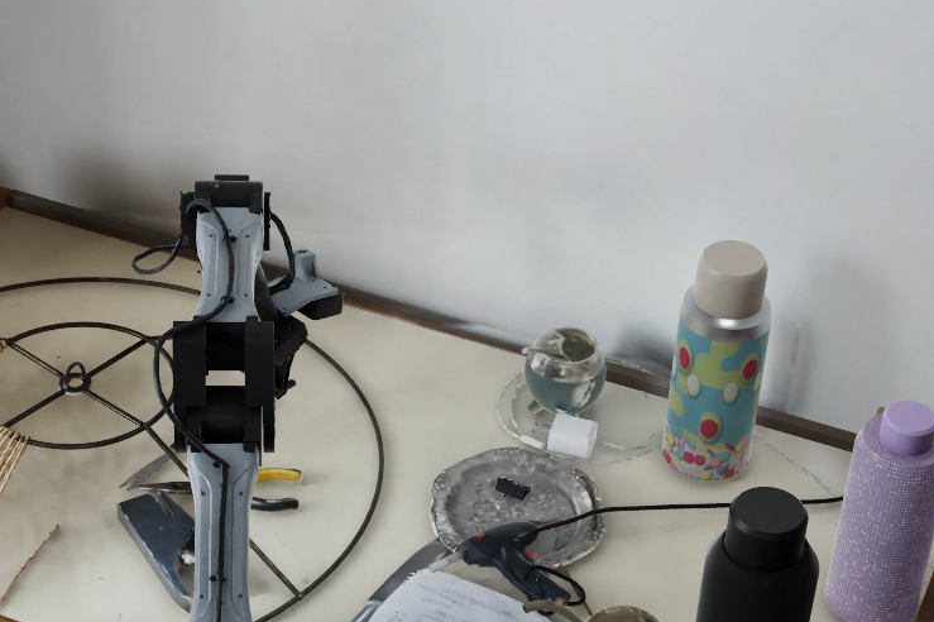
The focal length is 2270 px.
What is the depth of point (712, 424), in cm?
237.4
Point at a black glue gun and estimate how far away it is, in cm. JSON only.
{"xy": [489, 548], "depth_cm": 227.4}
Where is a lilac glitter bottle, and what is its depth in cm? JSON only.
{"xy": [882, 563], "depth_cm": 221.0}
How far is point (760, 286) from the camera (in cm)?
229.0
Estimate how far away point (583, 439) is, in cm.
242.8
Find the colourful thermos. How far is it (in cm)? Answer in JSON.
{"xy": [726, 408], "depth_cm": 236.2}
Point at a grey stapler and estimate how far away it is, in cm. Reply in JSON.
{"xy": [159, 542], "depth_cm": 226.2}
